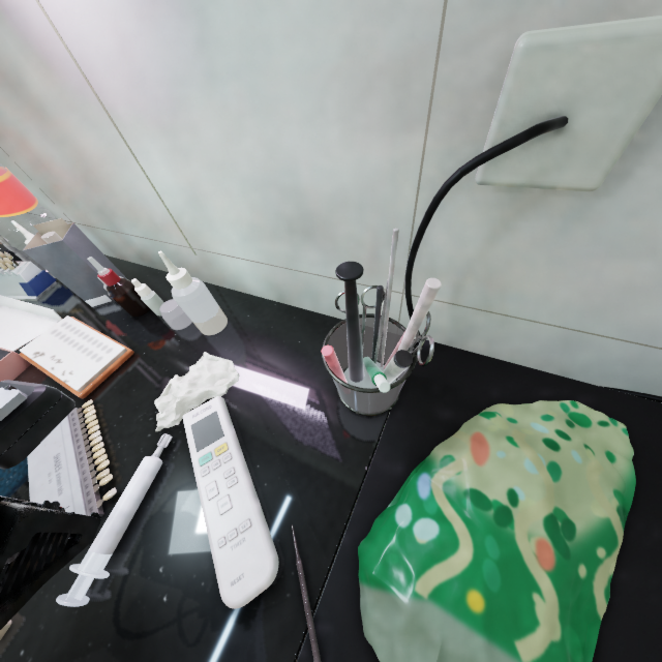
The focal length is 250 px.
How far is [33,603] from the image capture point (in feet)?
0.681

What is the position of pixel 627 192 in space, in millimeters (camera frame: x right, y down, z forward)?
(213, -99, 183)

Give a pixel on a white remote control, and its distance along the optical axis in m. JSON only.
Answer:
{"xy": [235, 507], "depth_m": 0.220}

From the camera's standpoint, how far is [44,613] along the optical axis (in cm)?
20.3

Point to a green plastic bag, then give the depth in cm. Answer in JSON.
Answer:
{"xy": [517, 571], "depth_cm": 16.7}

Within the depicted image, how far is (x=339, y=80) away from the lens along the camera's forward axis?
0.666 ft

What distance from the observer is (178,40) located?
0.755 ft

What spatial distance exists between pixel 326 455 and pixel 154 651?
0.581 feet

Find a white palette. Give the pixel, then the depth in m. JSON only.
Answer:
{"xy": [69, 355], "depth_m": 0.347}

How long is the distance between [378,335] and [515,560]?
0.193 metres

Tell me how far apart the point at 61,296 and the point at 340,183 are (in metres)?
0.559

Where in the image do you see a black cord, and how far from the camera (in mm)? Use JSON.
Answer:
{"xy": [525, 134], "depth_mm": 148}

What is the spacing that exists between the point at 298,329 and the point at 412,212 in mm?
200

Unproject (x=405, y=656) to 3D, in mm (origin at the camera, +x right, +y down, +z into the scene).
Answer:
(47, 203, 158)

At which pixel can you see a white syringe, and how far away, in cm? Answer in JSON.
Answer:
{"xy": [84, 578], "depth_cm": 20.4}

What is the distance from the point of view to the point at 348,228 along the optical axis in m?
0.303

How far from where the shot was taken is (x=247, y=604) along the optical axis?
7.59 inches

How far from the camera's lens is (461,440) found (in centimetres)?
23.1

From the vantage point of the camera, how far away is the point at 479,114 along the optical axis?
184 mm

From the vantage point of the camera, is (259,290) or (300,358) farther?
(259,290)

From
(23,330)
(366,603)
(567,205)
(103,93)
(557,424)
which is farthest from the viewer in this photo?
(23,330)

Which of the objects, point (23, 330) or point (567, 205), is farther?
point (23, 330)

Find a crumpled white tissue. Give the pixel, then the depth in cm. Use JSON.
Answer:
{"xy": [183, 389], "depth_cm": 29.3}
